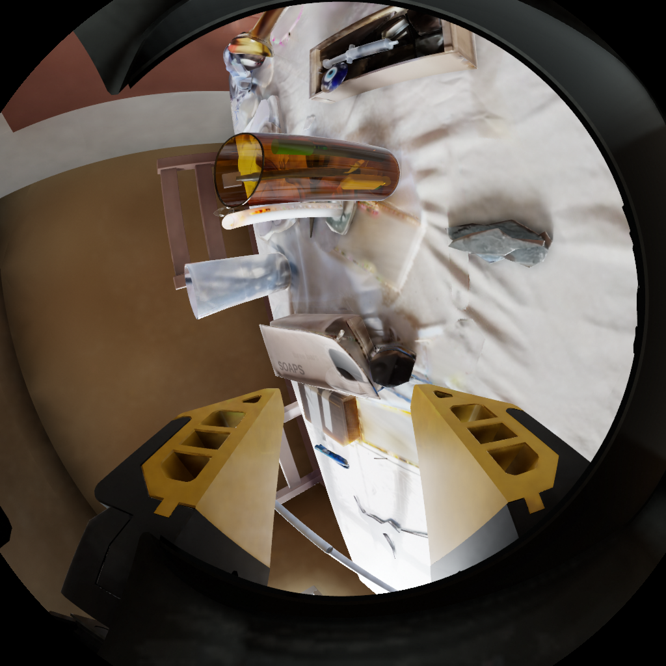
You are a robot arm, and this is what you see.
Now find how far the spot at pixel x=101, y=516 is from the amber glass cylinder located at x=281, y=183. 230 mm.
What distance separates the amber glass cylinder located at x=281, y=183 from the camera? 199 mm.
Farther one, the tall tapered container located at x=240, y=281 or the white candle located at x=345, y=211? The tall tapered container.
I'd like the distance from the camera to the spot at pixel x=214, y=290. 441 mm.
